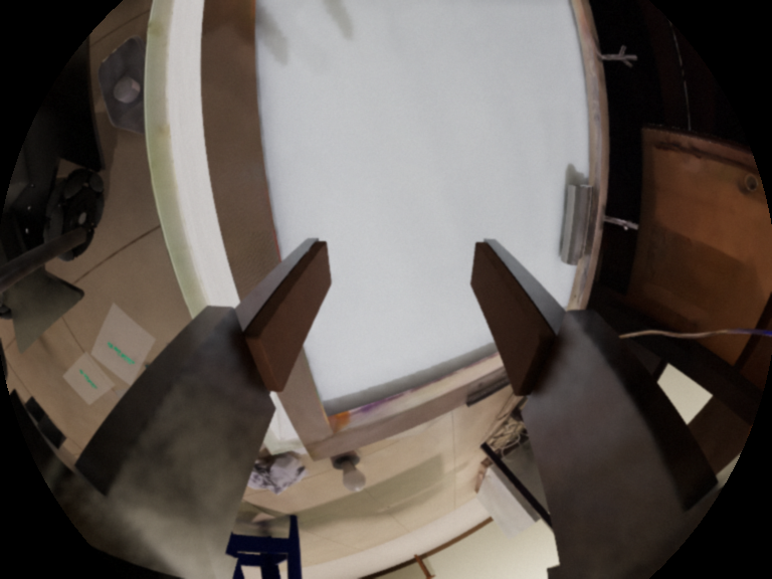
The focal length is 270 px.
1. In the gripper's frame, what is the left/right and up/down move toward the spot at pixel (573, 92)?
Right: 24.2 centimetres, up: 15.5 centimetres
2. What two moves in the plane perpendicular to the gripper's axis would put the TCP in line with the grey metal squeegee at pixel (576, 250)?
Right: 24.9 centimetres, down: 7.0 centimetres
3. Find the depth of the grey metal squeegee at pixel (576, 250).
30.9 centimetres
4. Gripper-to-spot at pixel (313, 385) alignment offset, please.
Left: 7.3 centimetres, down: 15.0 centimetres
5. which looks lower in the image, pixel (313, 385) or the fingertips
Pixel (313, 385)
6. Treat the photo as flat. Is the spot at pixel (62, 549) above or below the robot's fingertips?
Below
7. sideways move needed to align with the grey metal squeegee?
Right: 24.9 centimetres
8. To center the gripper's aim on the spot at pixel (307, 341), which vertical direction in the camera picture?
Down
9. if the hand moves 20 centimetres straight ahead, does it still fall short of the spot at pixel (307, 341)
No
